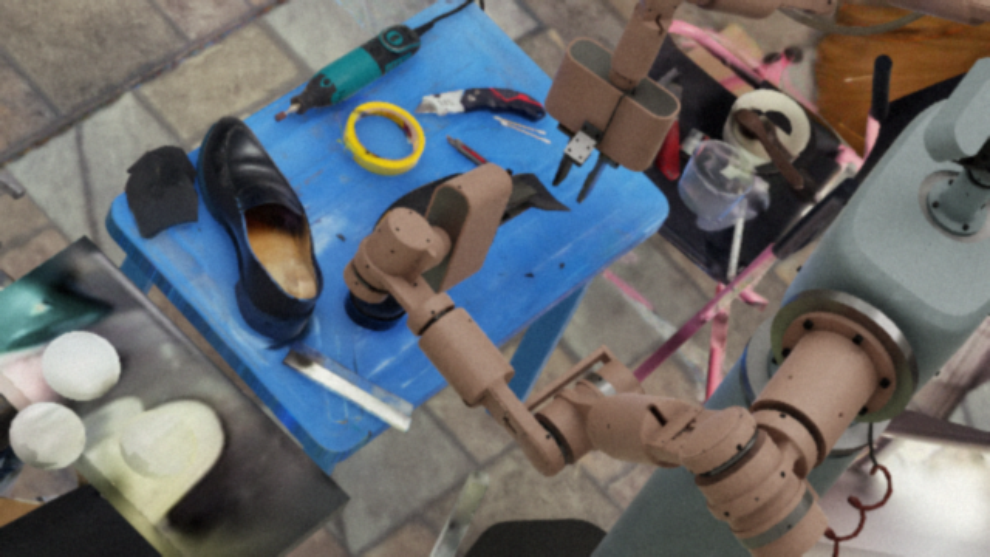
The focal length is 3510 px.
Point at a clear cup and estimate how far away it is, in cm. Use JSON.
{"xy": [707, 175], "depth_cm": 479.4}
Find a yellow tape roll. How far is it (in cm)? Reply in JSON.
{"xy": [418, 133], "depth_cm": 438.0}
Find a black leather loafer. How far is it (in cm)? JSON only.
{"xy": [271, 296], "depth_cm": 412.2}
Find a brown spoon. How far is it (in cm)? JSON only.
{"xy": [783, 164], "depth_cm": 478.3}
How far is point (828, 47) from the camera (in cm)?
543.0
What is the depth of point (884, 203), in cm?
368.4
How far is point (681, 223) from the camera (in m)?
4.739
